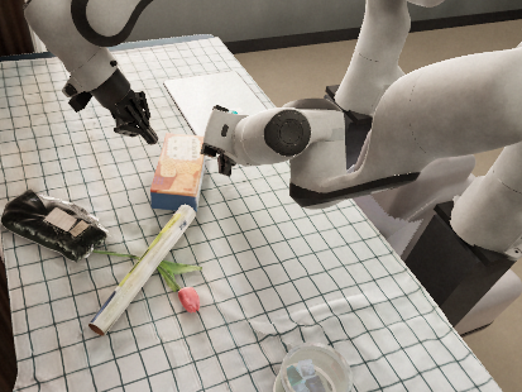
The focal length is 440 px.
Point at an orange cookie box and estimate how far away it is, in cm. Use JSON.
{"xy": [168, 191], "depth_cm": 87.7}
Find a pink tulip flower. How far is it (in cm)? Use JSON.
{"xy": [183, 295], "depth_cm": 75.4}
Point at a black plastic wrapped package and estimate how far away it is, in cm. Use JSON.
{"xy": [76, 238], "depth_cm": 81.8}
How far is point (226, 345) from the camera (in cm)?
72.9
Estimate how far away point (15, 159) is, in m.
0.983
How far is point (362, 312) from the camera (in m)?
0.790
